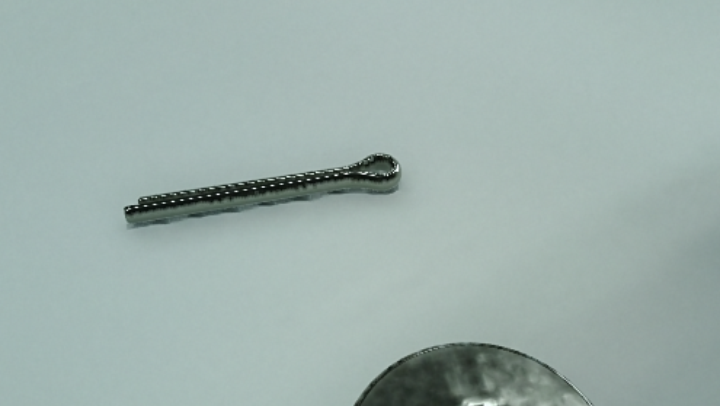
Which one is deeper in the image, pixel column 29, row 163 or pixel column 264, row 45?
pixel column 264, row 45
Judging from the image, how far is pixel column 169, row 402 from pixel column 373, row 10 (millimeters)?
111
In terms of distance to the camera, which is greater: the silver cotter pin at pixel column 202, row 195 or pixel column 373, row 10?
pixel column 373, row 10
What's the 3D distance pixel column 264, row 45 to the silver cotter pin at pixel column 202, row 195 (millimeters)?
51
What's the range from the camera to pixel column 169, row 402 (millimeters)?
122
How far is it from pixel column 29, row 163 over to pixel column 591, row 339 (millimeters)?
112
